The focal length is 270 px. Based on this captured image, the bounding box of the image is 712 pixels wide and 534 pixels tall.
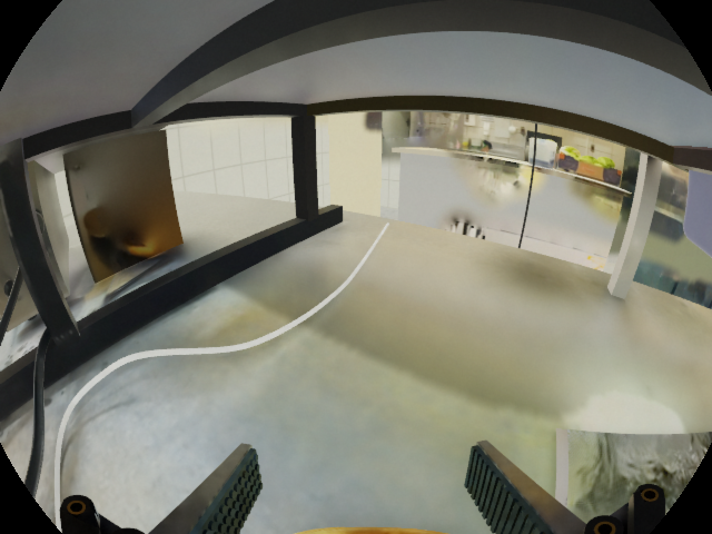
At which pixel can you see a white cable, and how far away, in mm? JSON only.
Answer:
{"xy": [241, 346], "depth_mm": 184}

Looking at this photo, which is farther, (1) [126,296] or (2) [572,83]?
(1) [126,296]

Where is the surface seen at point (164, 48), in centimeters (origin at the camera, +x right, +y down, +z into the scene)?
(-8.4, -9.6, 7.1)

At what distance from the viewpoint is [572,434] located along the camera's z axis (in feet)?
0.368

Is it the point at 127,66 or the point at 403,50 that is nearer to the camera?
the point at 127,66

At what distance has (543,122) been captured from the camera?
0.640 feet

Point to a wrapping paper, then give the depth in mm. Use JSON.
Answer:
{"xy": [563, 487], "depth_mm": 84}

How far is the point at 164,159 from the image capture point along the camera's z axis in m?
0.329

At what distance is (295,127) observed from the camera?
13.57 inches

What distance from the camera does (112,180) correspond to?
0.266m

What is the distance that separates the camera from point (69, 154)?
0.194 meters

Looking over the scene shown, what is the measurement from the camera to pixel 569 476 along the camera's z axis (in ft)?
0.289

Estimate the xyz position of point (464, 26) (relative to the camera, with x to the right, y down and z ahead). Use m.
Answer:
(0.029, -0.065, 0.050)

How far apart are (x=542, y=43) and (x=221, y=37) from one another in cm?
13.4

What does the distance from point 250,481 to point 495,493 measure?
0.284 ft

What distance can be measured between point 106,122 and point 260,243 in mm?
233

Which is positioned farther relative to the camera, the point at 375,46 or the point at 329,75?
the point at 329,75

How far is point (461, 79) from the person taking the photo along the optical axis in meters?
0.164
